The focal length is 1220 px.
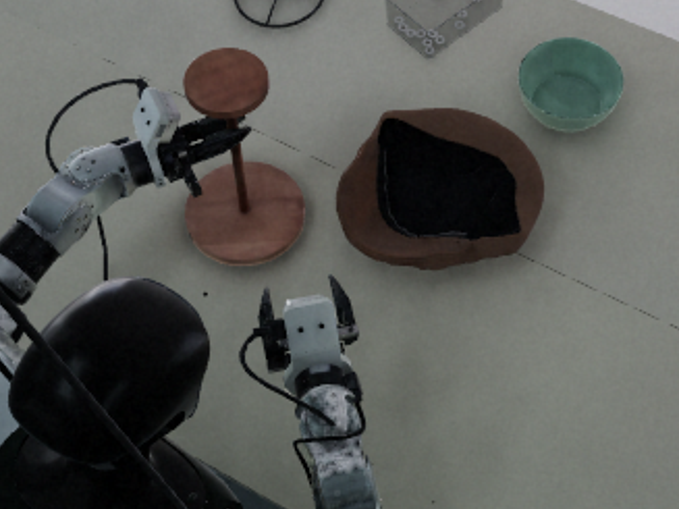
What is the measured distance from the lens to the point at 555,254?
1442mm

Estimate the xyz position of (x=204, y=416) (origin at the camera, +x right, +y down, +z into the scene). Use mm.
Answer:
(-148, 178, 1358)

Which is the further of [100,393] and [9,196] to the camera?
[9,196]

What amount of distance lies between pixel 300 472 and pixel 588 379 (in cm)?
33.5

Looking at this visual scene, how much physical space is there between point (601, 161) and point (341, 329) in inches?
19.17

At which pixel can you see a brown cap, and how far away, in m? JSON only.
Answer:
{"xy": [422, 177], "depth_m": 1.477}

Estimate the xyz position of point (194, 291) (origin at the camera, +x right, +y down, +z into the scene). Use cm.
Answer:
(-17.1, 4.3, 143.7)

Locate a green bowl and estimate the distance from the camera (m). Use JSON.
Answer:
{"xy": [549, 86], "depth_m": 1.560}

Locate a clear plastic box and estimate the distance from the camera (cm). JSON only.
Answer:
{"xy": [453, 21], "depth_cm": 156.9}

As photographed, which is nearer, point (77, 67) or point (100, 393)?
point (100, 393)

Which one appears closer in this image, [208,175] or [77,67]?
[208,175]

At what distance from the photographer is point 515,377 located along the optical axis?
4.480 feet

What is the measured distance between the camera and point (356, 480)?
1094 mm

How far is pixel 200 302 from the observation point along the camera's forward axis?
1.430 metres

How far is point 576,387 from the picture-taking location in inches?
53.40

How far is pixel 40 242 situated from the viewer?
1.246 metres

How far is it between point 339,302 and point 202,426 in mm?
242

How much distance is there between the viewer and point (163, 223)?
1487 mm

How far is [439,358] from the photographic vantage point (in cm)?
138.1

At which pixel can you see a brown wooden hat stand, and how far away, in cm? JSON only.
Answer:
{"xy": [229, 221], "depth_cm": 145.9}

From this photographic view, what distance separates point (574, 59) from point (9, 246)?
74.9 centimetres
